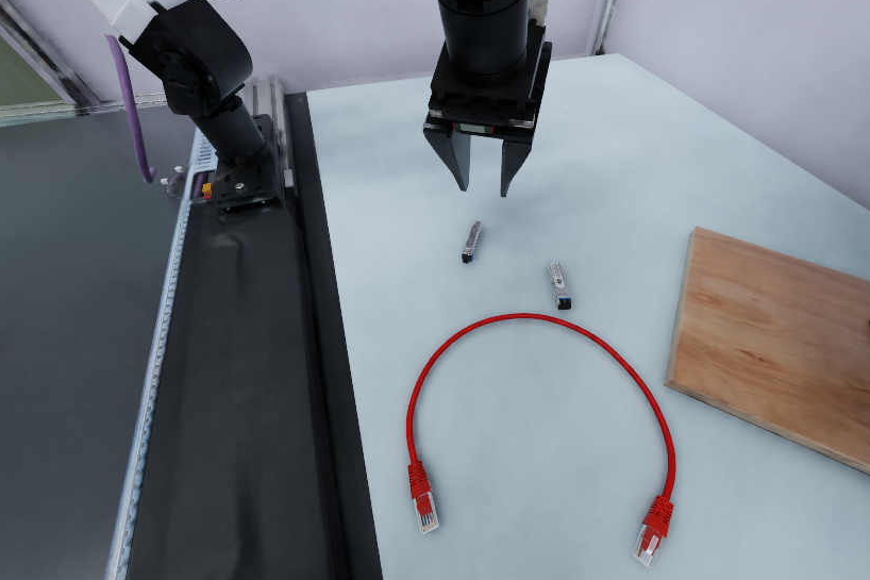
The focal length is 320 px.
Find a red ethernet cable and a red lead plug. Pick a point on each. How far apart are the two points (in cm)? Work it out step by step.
Red ethernet cable: at (411, 408), depth ≈ 26.3 cm
Red lead plug: at (655, 523), depth ≈ 22.0 cm
Offset across the image ≈ 19.1 cm
Depth offset = 26.3 − 22.0 = 4.3 cm
Total distance = √(offset across the image² + depth offset²) = √(19.1² + 4.3²) = 19.6 cm
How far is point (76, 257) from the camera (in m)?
0.354
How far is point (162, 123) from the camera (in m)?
0.515
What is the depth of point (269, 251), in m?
0.362
